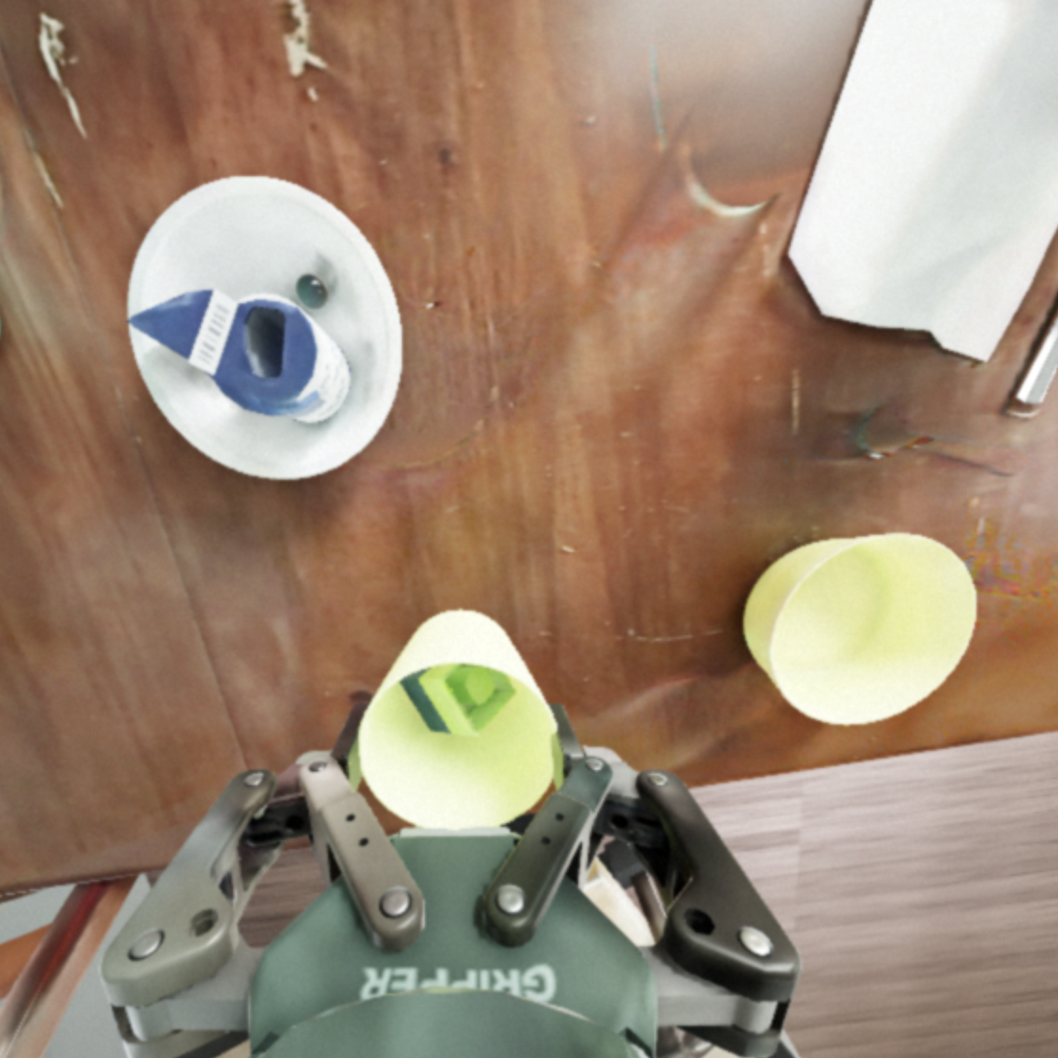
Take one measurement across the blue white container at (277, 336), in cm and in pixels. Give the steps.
Physical size ≈ 5.0 cm
Edge pixels: (218, 384), (282, 298)
Size in the image = √((282 - 218)² + (384 - 298)²) = 107 px
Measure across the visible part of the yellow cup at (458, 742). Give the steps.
Physical size ≈ 8.0 cm
Edge pixels: (407, 820), (518, 654)
Size in the image = √((518 - 407)² + (820 - 654)²) = 200 px
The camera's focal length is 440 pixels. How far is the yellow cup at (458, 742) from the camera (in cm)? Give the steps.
Distance from the camera = focal length × physical size / size in the image = 440 × 8.0 / 200 = 17.6 cm
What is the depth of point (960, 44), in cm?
22.2
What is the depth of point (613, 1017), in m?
0.08
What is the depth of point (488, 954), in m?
0.09
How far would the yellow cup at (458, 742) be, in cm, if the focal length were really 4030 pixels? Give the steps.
Distance from the camera = focal length × physical size / size in the image = 4030 × 8.0 / 200 = 161.2 cm
